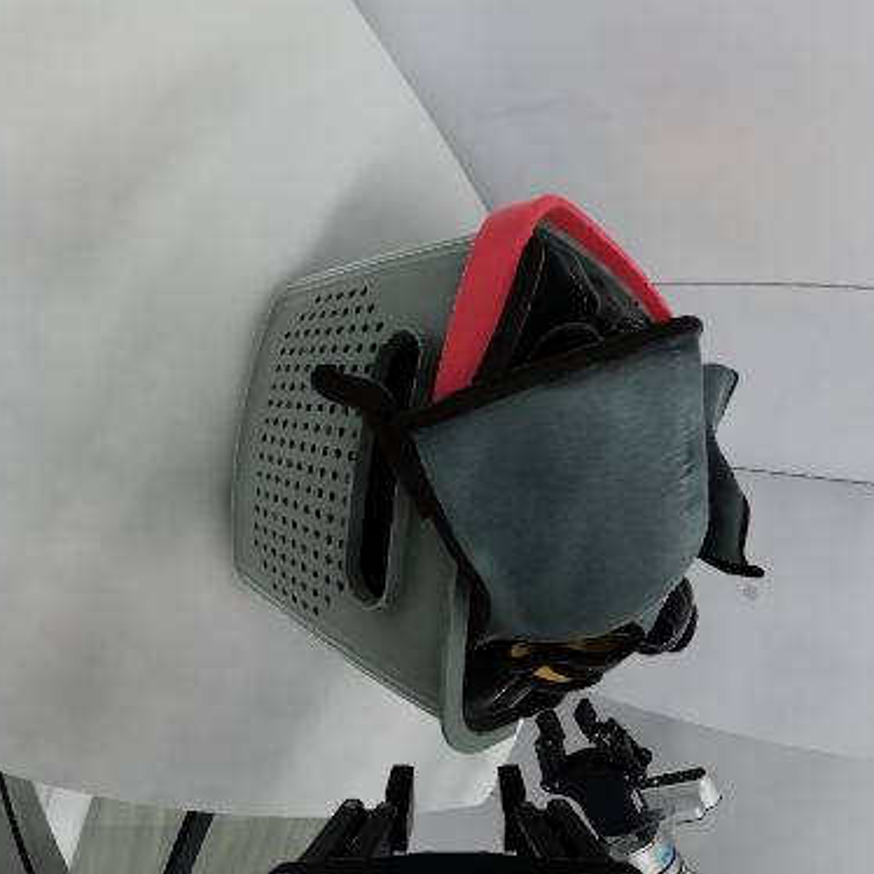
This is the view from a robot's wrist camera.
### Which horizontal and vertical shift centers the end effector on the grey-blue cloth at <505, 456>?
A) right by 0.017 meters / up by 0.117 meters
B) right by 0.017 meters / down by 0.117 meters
A

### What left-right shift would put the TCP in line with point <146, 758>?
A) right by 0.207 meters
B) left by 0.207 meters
B

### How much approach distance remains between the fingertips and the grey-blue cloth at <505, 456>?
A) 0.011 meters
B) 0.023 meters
A

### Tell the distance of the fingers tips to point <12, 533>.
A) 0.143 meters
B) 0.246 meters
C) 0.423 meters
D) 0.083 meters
B

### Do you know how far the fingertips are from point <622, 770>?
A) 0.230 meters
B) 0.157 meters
A

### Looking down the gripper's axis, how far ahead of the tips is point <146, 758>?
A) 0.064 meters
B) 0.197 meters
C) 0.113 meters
C

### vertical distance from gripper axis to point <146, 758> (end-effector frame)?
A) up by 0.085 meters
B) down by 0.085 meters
B

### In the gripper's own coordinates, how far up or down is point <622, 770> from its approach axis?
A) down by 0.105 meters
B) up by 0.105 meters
A

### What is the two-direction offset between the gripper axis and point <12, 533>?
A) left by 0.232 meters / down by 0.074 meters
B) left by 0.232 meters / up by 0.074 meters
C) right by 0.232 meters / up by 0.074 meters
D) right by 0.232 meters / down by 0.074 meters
B

